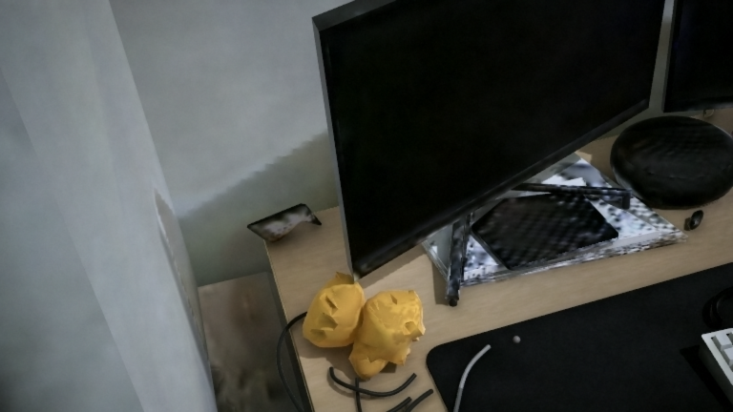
the black flat slab at pixel [569, 228] further from lens than the monitor at pixel [425, 163]
Return a boolean. True
point [564, 392] further from lens than the black rounded case at pixel [645, 158]
Return a boolean. False
point [553, 171] further from lens than point [445, 405]
Return a boolean. True
distance camera point [638, 206]
Reply in plain English. Its depth is about 116.2 centimetres.
